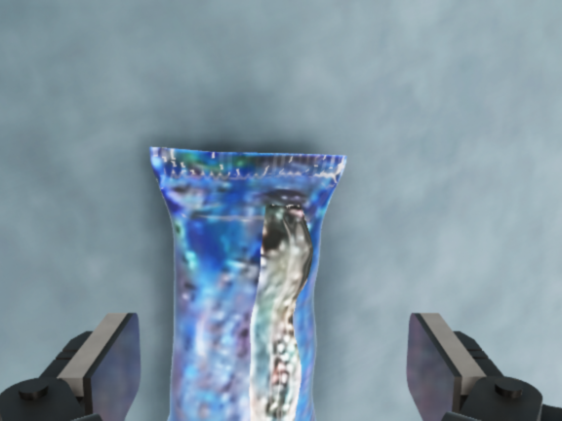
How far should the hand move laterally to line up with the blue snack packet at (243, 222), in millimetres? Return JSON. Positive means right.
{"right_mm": -10}
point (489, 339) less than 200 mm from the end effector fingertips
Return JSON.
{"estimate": true}
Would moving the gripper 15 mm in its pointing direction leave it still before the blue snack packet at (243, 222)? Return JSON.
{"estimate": true}
